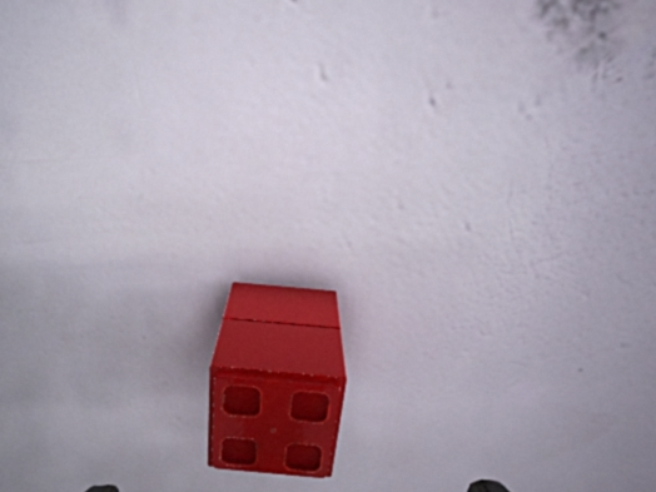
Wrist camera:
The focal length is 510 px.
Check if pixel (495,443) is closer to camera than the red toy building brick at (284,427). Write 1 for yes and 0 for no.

0

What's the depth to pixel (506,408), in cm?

17.2 cm

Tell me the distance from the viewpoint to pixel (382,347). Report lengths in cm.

16.0 cm

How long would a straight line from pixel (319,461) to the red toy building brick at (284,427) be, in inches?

0.5 in

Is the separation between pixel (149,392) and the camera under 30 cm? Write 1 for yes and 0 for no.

1

